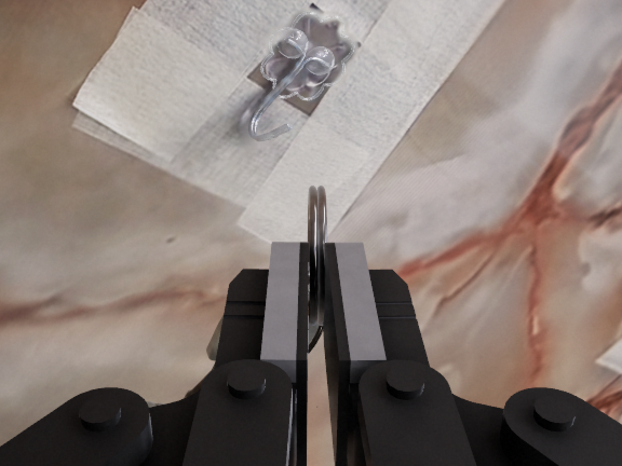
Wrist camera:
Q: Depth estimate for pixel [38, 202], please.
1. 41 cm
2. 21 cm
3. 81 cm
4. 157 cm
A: 2.
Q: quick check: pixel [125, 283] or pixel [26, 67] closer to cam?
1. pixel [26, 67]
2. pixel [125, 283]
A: 1.
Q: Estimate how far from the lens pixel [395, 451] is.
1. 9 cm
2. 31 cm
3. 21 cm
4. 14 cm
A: 1.
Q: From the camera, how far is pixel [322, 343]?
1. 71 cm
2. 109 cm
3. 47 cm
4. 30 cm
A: 4.
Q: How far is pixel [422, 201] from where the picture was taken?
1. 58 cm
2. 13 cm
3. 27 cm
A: 3.
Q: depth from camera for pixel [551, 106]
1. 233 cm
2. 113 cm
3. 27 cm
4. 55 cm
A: 3.
